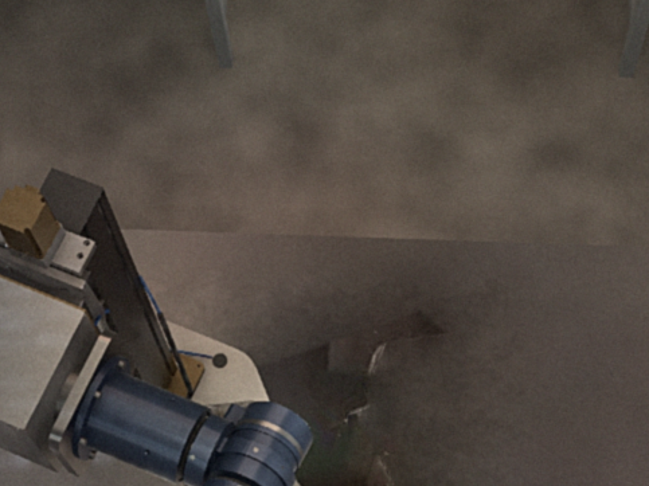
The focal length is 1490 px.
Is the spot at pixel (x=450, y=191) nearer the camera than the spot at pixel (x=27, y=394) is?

No

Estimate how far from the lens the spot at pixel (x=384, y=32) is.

The estimated depth of the spot at pixel (x=384, y=32) from the camera is 3.48 m.

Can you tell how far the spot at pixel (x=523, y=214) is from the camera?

The camera is separated from the spot at pixel (x=523, y=214) by 3.28 m.

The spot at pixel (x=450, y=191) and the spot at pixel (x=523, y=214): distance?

Measured point to point, the spot at pixel (x=450, y=191) and the spot at pixel (x=523, y=214) are 0.17 m apart.

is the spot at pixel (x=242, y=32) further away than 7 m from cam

No

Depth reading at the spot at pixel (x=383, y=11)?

The estimated depth of the spot at pixel (x=383, y=11) from the camera is 3.50 m.

